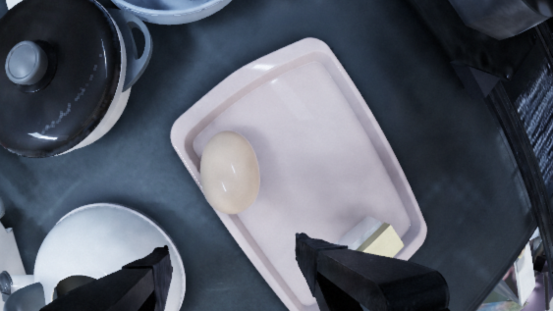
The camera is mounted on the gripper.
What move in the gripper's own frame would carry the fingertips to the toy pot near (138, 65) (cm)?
5cm to the left, then 8cm up, then 9cm forward

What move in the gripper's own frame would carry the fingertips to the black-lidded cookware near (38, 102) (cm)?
11cm to the left, then 6cm up, then 6cm forward

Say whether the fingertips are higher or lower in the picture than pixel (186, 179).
lower

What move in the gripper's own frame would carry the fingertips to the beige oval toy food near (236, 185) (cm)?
1cm to the right, then 0cm up, then 7cm forward

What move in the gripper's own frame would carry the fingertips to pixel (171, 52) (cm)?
4cm to the left, then 9cm up, then 14cm forward

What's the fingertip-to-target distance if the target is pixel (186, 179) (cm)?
approximately 12cm

